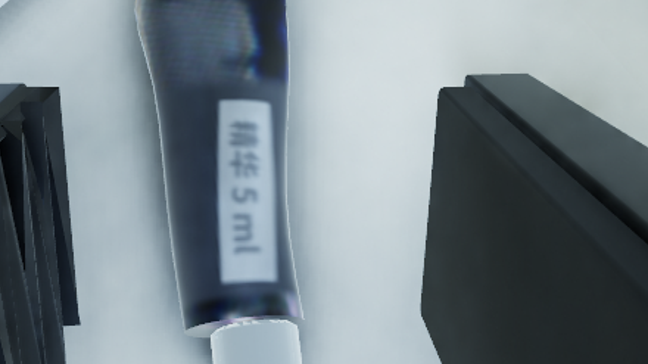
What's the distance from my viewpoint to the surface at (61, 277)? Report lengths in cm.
8.0 cm
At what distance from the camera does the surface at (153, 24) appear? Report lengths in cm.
12.8 cm
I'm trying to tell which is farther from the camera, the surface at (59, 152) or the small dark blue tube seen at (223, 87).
the small dark blue tube seen at (223, 87)
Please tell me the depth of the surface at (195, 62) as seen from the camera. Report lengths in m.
0.122 m
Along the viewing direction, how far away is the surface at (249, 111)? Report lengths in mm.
119 mm
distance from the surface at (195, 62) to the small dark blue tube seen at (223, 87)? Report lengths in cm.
0.7 cm
